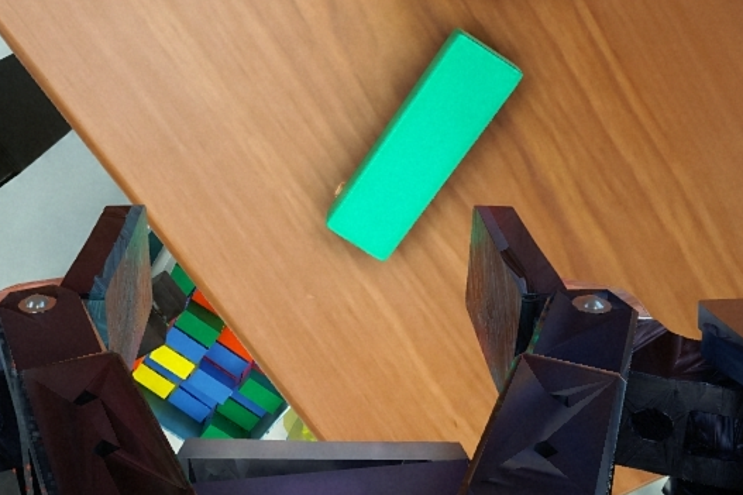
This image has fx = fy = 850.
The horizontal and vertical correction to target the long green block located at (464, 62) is two inches right and zero inches up.
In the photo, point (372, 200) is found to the right of the gripper.
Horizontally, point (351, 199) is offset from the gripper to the right.
